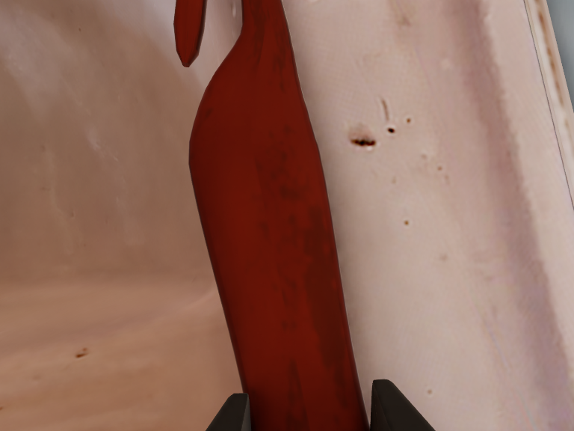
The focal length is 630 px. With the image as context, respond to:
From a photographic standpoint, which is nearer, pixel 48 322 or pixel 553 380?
pixel 553 380

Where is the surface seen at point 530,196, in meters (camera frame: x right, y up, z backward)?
(0.056, 0.004, -0.142)

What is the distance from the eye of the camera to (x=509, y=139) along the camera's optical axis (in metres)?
0.144

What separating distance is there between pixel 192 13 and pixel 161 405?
0.155 meters

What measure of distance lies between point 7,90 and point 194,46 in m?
0.279

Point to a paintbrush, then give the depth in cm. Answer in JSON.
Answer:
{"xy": [295, 240], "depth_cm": 11.7}

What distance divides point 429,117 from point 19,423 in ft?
0.612

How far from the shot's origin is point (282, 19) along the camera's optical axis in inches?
5.02

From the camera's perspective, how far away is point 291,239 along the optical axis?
117mm

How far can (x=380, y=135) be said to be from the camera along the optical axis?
5.98 inches

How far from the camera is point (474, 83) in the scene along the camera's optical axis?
149mm

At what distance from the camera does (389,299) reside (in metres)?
0.147

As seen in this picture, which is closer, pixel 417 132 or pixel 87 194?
pixel 417 132

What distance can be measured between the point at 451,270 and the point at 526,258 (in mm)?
17

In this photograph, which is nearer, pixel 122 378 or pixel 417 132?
pixel 417 132

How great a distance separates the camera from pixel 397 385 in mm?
145

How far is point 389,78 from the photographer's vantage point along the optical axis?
0.503 feet

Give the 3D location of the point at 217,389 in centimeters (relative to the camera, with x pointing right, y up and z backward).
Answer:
(-2.6, -6.4, -23.4)
